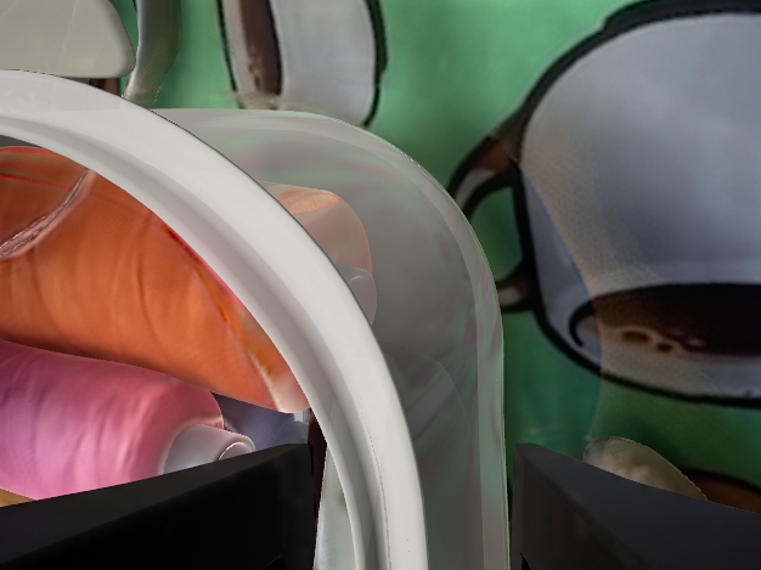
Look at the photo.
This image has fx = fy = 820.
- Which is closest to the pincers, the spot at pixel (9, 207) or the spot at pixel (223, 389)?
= spot at pixel (223, 389)
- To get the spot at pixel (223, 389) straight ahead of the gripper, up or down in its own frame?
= up
